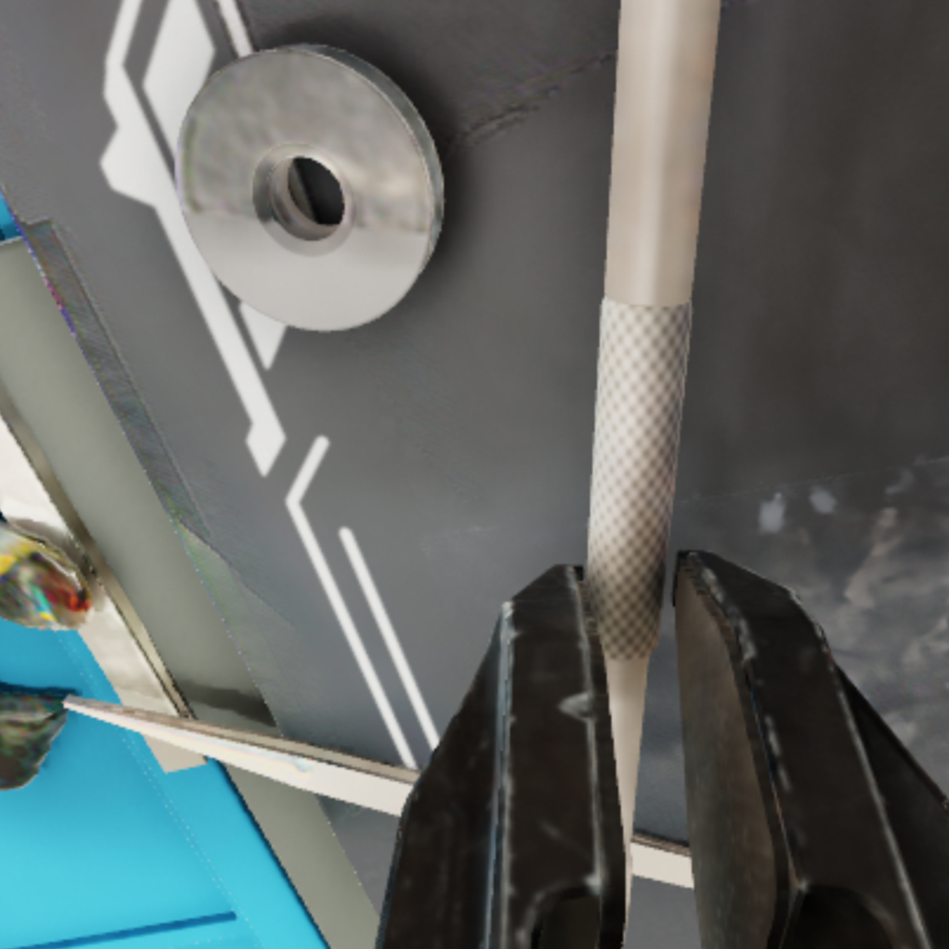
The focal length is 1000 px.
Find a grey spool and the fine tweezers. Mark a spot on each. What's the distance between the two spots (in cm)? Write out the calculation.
Grey spool: pixel (334, 90), depth ≈ 10.7 cm
Fine tweezers: pixel (298, 768), depth ≈ 16.8 cm
Gap across the image ≈ 8.5 cm
Depth gap = 16.8 - 10.7 = 6.1 cm
Straight-line distance = sqrt(gap across the image^2 + depth gap^2) = sqrt(8.5^2 + 6.1^2) = 10.5 cm
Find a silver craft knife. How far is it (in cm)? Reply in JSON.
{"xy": [638, 459], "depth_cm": 9.4}
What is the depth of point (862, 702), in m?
0.080
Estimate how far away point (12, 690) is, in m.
0.192
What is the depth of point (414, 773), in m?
0.171
